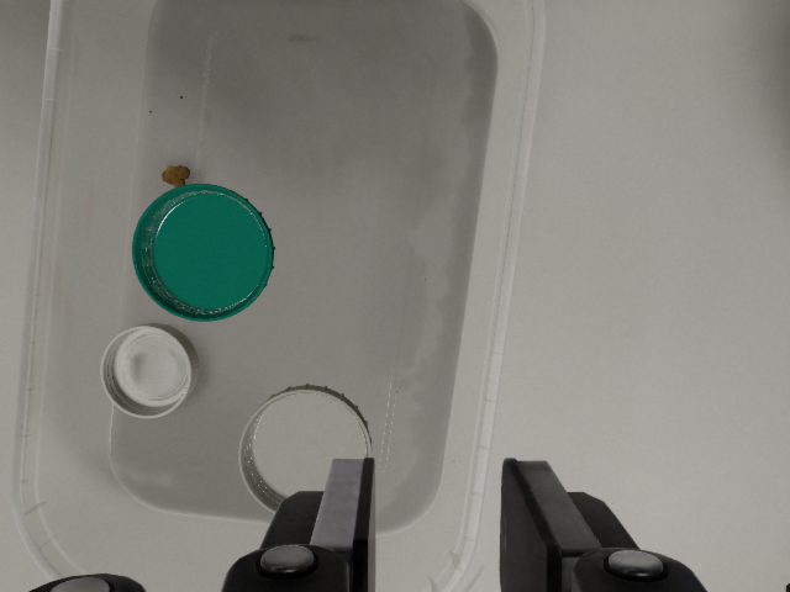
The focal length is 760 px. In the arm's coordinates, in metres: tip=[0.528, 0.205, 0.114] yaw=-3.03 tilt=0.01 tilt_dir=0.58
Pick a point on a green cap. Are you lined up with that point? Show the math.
Green cap: at (196, 232)
Spot straight below the gripper: (420, 378)
Gap right in the image ≈ -0.068 m
Gap up in the image ≈ 0.046 m
Image right, in the arm's axes = (cos(yaw), sin(yaw)) = (cos(-3.03), sin(-3.03)) = (-0.994, -0.111)
Image up, in the arm's axes = (-sin(yaw), cos(yaw)) = (0.111, -0.994)
Move = gap right * image right + gap up * image up = -0.068 * (-0.994, -0.111) + 0.046 * (0.111, -0.994) = (0.073, -0.038) m
Goal = tip + move = (0.528, 0.205) + (0.073, -0.038) = (0.601, 0.167) m
Length of the move = sqrt(0.073^2 + (-0.038)^2) = 0.082 m
Lined up (within 0.02 m)? 0.082 >= 0.02, so no
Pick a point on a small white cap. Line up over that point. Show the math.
Small white cap: at (167, 368)
Spot straight below the gripper: (420, 378)
Gap right in the image ≈ -0.078 m
Gap up in the image ≈ 0.004 m
Image right, in the arm's axes = (cos(yaw), sin(yaw)) = (cos(-3.03), sin(-3.03)) = (-0.994, -0.111)
Image up, in the arm's axes = (-sin(yaw), cos(yaw)) = (0.111, -0.994)
Move = gap right * image right + gap up * image up = -0.078 * (-0.994, -0.111) + 0.004 * (0.111, -0.994) = (0.078, 0.005) m
Goal = tip + move = (0.528, 0.205) + (0.078, 0.005) = (0.606, 0.210) m
Length of the move = sqrt(0.078^2 + 0.005^2) = 0.078 m
Lined up before moving (within 0.02 m)? 0.078 >= 0.02, so no
